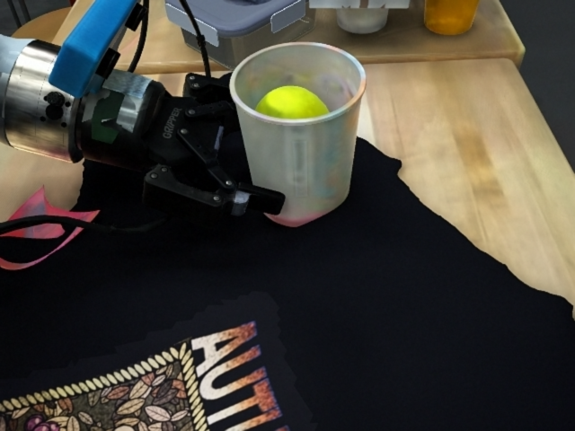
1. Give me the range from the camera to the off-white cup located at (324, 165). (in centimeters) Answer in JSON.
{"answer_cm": 38.1}
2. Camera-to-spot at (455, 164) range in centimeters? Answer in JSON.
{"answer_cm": 49.4}
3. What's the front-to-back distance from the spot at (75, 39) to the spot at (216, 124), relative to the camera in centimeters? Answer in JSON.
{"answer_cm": 11.9}
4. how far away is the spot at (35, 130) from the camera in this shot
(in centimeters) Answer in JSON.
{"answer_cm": 38.1}
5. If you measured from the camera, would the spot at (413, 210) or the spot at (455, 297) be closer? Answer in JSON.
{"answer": "spot at (455, 297)"}
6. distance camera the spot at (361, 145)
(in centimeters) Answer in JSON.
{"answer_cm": 50.5}
